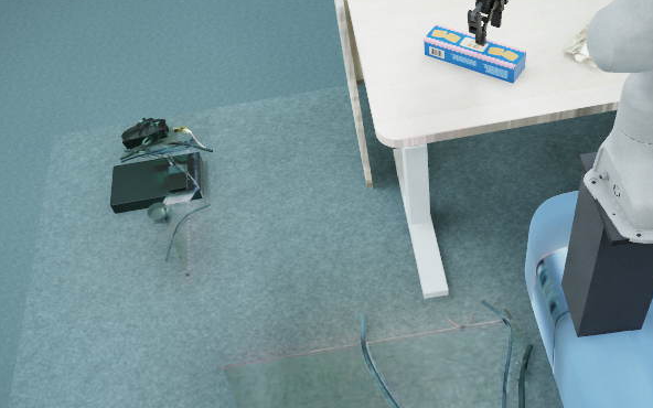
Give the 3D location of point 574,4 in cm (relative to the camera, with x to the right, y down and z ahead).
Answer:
(55.5, -44.6, 175.4)

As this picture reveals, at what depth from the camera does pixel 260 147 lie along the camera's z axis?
2.653m

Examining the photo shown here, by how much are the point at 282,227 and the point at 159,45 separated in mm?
1092

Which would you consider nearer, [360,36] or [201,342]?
[360,36]

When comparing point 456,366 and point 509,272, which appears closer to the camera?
point 456,366

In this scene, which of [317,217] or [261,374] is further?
[317,217]

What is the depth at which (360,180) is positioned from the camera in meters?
2.503

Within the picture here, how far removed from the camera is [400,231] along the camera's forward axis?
235.6 centimetres

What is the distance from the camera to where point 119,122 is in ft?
9.266

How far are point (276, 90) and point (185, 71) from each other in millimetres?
391

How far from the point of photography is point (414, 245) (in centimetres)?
228.1

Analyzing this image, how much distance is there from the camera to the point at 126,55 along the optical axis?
306.4 cm

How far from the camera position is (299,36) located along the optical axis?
2994mm

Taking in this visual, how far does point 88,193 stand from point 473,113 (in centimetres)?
152.2

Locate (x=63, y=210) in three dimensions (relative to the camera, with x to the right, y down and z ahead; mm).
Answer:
(-879, 20, 2593)

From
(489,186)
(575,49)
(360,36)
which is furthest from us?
(489,186)

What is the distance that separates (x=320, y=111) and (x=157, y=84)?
665 millimetres

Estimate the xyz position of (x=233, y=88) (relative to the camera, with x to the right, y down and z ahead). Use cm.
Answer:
(-34.3, -42.3, 285.8)

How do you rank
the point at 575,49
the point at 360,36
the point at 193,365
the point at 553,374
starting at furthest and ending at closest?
the point at 193,365
the point at 553,374
the point at 360,36
the point at 575,49

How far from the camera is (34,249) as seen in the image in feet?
8.204

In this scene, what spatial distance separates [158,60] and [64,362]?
1293 mm

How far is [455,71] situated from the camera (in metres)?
1.671

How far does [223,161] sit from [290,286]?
575 mm
